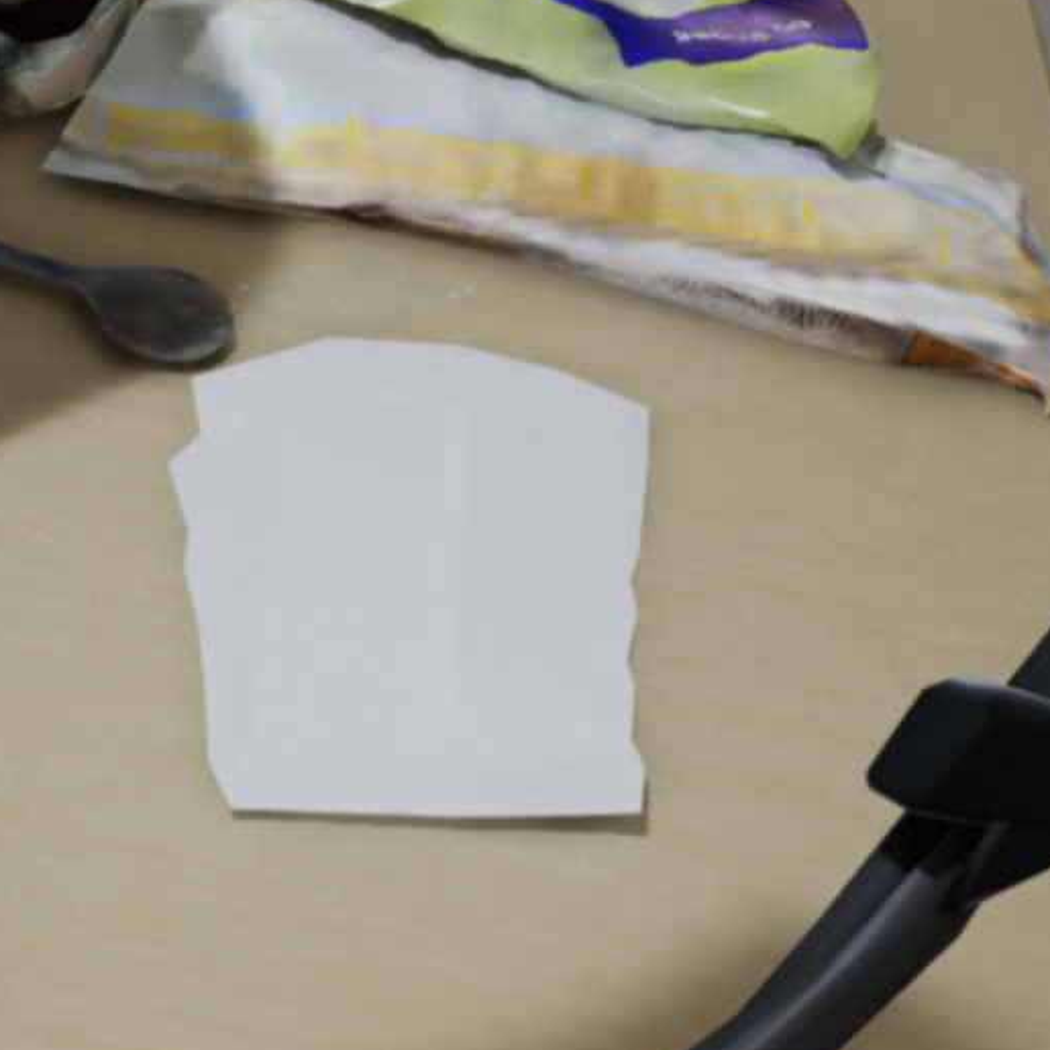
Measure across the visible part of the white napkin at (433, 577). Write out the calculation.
Real size ≈ 11.1 cm
Edges: (185, 575), (629, 580)
Apparent size = √((629 − 185)² + (580 − 575)²) = 444 px
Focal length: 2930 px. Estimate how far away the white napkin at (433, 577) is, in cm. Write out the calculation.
Distance from the camera = focal length × real size ÷ apparent size = 2930 × 11.1 ÷ 444 = 73.2 cm
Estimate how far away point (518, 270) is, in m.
0.805
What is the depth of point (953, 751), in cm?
15.9
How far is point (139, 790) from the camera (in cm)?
64.4
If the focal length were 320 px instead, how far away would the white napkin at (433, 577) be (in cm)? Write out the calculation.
Distance from the camera = focal length × real size ÷ apparent size = 320 × 11.1 ÷ 444 = 8.0 cm
